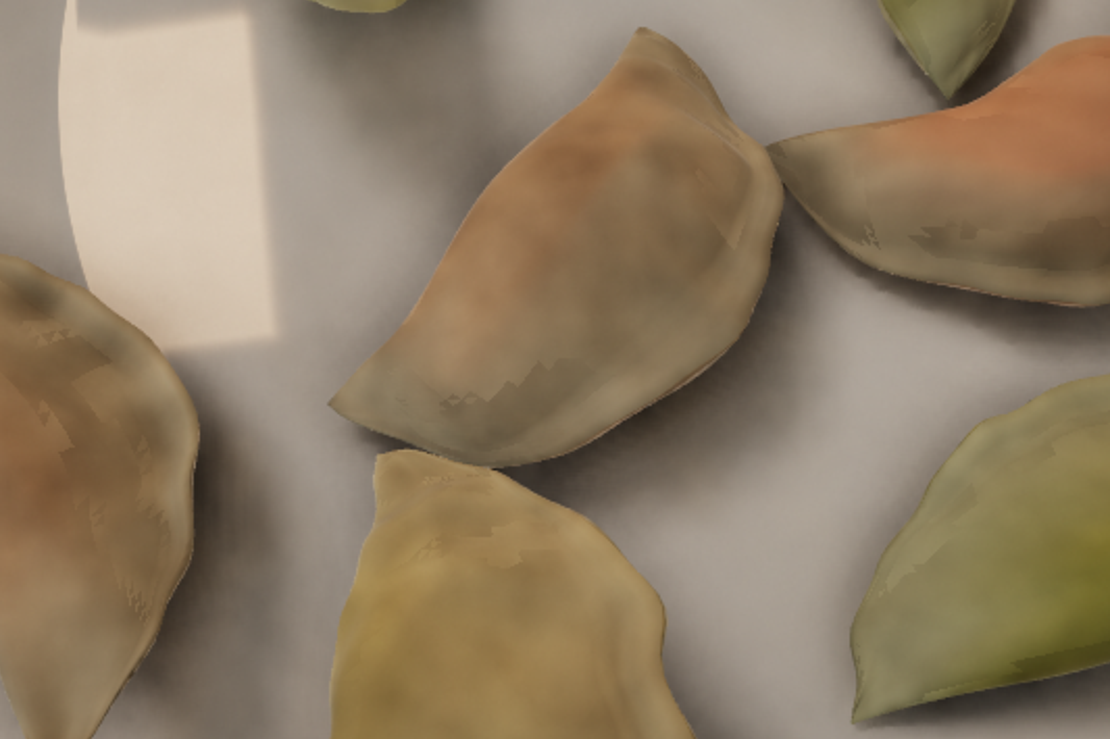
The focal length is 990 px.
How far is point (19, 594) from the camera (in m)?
0.092
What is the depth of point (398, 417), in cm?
10.9
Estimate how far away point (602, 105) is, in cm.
10.6
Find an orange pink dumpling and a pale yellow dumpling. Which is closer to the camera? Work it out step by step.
Orange pink dumpling: at (1044, 169), depth ≈ 10.0 cm
Pale yellow dumpling: at (536, 660), depth ≈ 7.4 cm
Compare the depths: 7.4 < 10.0
Closer: pale yellow dumpling
